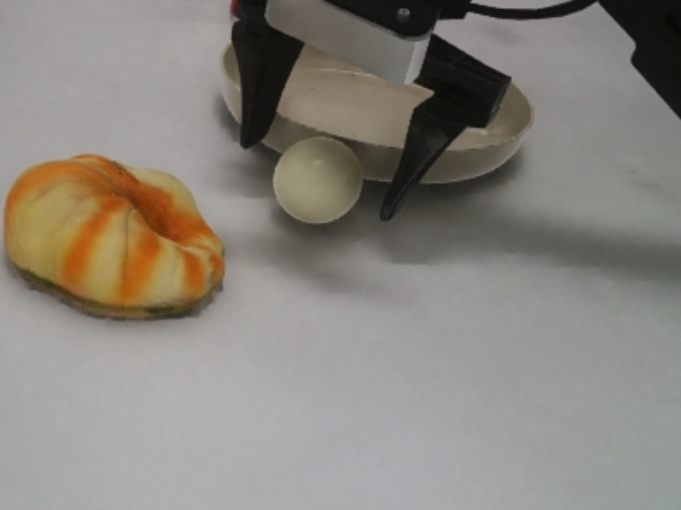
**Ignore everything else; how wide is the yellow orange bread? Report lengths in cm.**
About 11 centimeters.

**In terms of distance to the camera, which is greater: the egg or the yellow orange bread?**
The egg.

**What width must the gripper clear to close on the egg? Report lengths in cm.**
About 5 centimeters.

